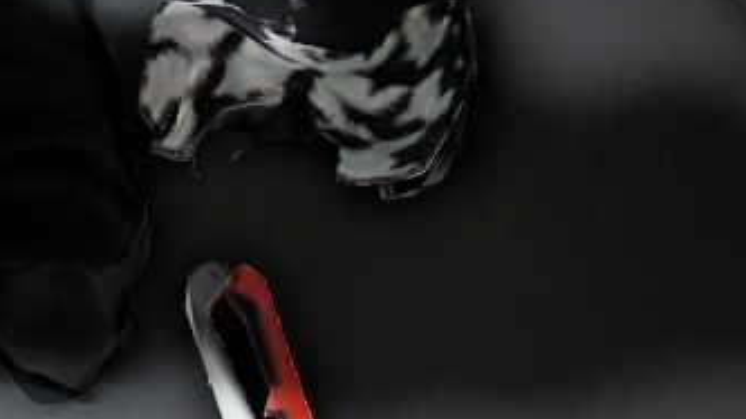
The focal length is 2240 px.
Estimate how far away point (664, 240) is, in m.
0.554
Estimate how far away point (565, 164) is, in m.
0.563
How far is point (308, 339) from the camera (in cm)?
54.1
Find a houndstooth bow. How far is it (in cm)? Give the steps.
Pixel: (229, 88)
Edges: (141, 80), (476, 99)
Apparent size = sqrt((476 - 141)^2 + (99 - 80)^2) = 336 px
True size: about 8.5 cm
Depth = focal length * true size / apparent size = 2240 * 8.5 / 336 = 56.7 cm
